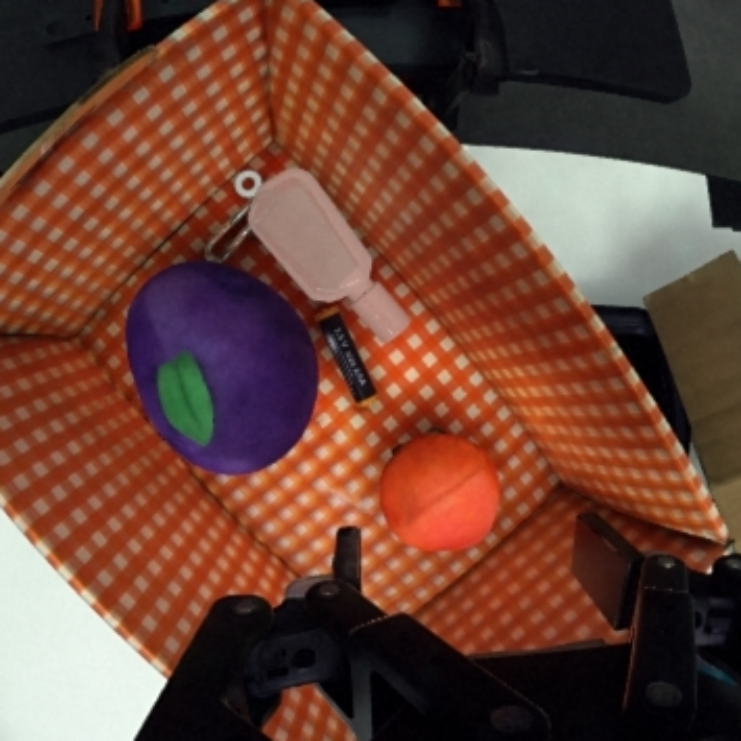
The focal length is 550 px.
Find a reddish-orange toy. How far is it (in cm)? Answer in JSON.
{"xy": [451, 476], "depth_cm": 20.3}
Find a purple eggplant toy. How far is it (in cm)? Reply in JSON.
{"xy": [228, 397], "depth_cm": 17.3}
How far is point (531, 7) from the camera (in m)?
0.281
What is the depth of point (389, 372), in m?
0.241
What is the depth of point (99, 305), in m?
0.222
